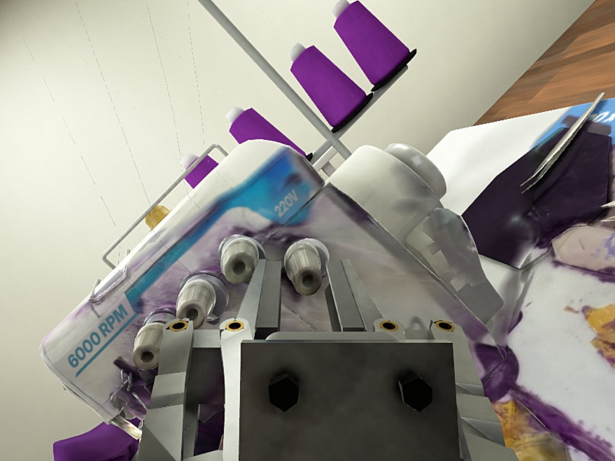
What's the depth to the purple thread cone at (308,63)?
Approximately 49.0 cm.
